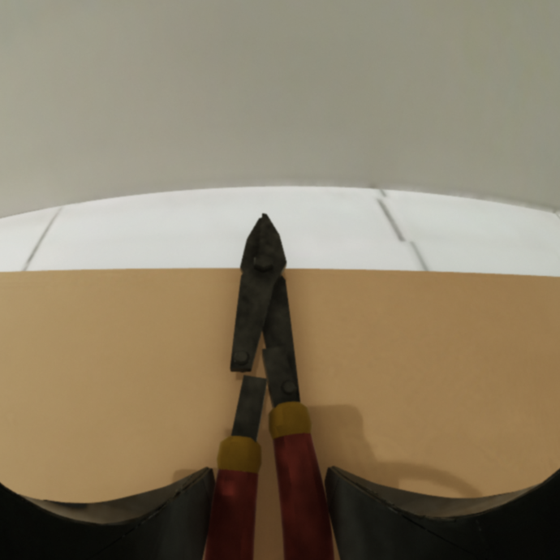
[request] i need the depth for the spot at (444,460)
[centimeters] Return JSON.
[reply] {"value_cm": 11.2}
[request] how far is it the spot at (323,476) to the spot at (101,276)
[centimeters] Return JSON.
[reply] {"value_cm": 17.5}
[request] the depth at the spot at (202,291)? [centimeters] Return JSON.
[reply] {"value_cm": 17.3}
